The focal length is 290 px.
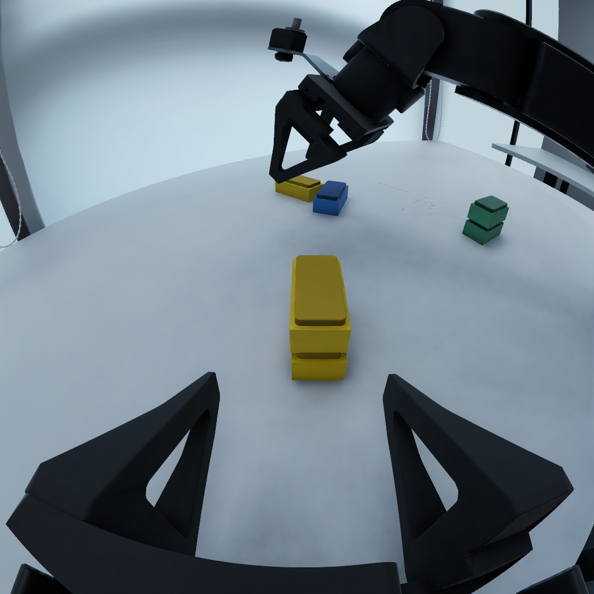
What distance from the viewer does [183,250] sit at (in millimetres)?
285

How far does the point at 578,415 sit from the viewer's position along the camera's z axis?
0.128 m

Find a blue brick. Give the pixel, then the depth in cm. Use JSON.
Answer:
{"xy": [337, 194], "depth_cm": 33.1}

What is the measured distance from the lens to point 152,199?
0.406m

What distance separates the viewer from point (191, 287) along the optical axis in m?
0.239

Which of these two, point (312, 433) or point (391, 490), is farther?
point (312, 433)

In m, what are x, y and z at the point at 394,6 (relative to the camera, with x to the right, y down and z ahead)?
(0.068, -0.205, 0.121)

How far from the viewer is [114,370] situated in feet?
0.562

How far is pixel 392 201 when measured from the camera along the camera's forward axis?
1.245ft

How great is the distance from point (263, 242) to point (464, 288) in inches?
7.98

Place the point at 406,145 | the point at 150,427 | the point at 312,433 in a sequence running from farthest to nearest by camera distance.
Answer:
the point at 406,145 > the point at 312,433 > the point at 150,427

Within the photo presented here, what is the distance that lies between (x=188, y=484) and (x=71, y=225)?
471 millimetres

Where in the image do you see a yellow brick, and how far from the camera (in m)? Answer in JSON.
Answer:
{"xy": [308, 317], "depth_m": 0.145}

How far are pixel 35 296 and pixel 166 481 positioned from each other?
270 mm

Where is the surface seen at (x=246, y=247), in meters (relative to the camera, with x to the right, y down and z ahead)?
(-0.051, -0.050, 0.285)

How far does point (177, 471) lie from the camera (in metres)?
0.082

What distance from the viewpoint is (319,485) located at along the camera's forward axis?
123 millimetres

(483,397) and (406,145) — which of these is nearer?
(483,397)

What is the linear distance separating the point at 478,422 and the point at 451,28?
25.9 centimetres
